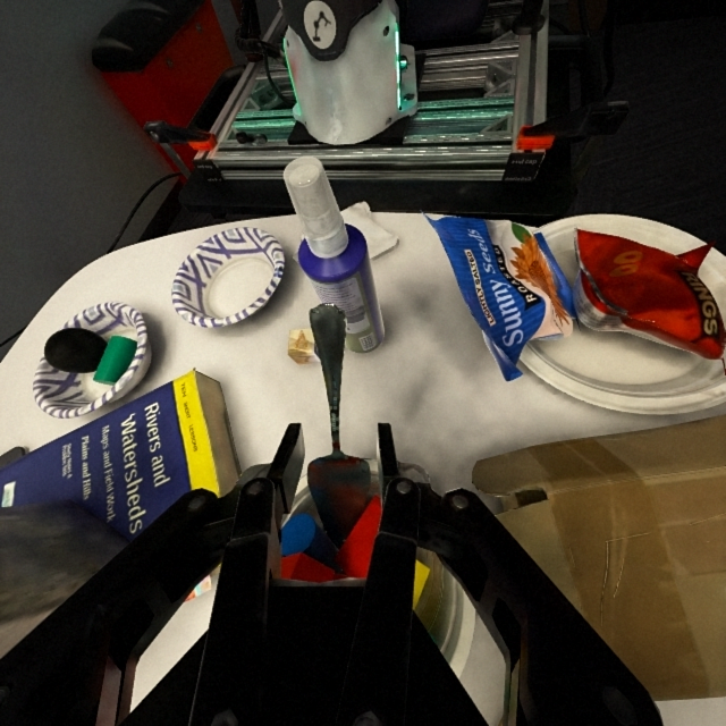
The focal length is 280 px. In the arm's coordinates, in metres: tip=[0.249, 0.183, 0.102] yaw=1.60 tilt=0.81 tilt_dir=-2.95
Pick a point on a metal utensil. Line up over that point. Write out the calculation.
Metal utensil: at (347, 495)
Where the gripper would land: (374, 450)
Gap right in the picture ≈ -0.016 m
Gap up in the picture ≈ -0.037 m
Picture right, in the arm's axes = (cos(yaw), sin(yaw)) = (cos(1.60), sin(1.60)) = (-0.029, 1.000)
Picture up, in the arm's axes = (-sin(yaw), cos(yaw)) = (-1.000, -0.029)
Move = gap right × picture right + gap up × picture up = -0.016 × (-0.029, 1.000) + (-0.037) × (-1.000, -0.029) = (0.037, -0.015) m
Goal = tip + move = (0.249, 0.183) + (0.037, -0.015) = (0.286, 0.168) m
Distance to move = √(0.037² + (-0.015)²) = 0.040 m
Lined up before moving (within 0.02 m)? 0.040 ≥ 0.02, so no
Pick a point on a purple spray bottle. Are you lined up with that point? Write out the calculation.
Purple spray bottle: at (340, 254)
Where the gripper would land: (374, 450)
Gap right in the picture ≈ -0.003 m
Gap up in the picture ≈ 0.119 m
Picture right, in the arm's axes = (cos(yaw), sin(yaw)) = (cos(1.60), sin(1.60)) = (-0.029, 1.000)
Picture up, in the arm's axes = (-sin(yaw), cos(yaw)) = (-1.000, -0.029)
Move = gap right × picture right + gap up × picture up = -0.003 × (-0.029, 1.000) + 0.119 × (-1.000, -0.029) = (-0.119, -0.006) m
Goal = tip + move = (0.249, 0.183) + (-0.119, -0.006) = (0.130, 0.177) m
Distance to move = √((-0.119)² + (-0.006)²) = 0.119 m
Lined up (within 0.02 m)? 0.119 ≥ 0.02, so no
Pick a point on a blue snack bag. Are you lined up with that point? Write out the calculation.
Blue snack bag: at (518, 312)
Where the gripper would land: (374, 450)
Gap right in the picture ≈ 0.125 m
Gap up in the picture ≈ 0.095 m
Picture right, in the arm's axes = (cos(yaw), sin(yaw)) = (cos(1.60), sin(1.60)) = (-0.029, 1.000)
Picture up, in the arm's axes = (-sin(yaw), cos(yaw)) = (-1.000, -0.029)
Move = gap right × picture right + gap up × picture up = 0.125 × (-0.029, 1.000) + 0.095 × (-1.000, -0.029) = (-0.099, 0.122) m
Goal = tip + move = (0.249, 0.183) + (-0.099, 0.122) = (0.150, 0.305) m
Distance to move = √((-0.099)² + 0.122²) = 0.157 m
Lined up (within 0.02 m)? 0.157 ≥ 0.02, so no
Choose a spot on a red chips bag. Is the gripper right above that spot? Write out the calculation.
Red chips bag: at (621, 302)
Where the gripper would land: (374, 450)
Gap right in the picture ≈ 0.221 m
Gap up in the picture ≈ 0.116 m
Picture right, in the arm's axes = (cos(yaw), sin(yaw)) = (cos(1.60), sin(1.60)) = (-0.029, 1.000)
Picture up, in the arm's axes = (-sin(yaw), cos(yaw)) = (-1.000, -0.029)
Move = gap right × picture right + gap up × picture up = 0.221 × (-0.029, 1.000) + 0.116 × (-1.000, -0.029) = (-0.122, 0.218) m
Goal = tip + move = (0.249, 0.183) + (-0.122, 0.218) = (0.127, 0.401) m
Distance to move = √((-0.122)² + 0.218²) = 0.250 m
Lined up (within 0.02 m)? 0.250 ≥ 0.02, so no
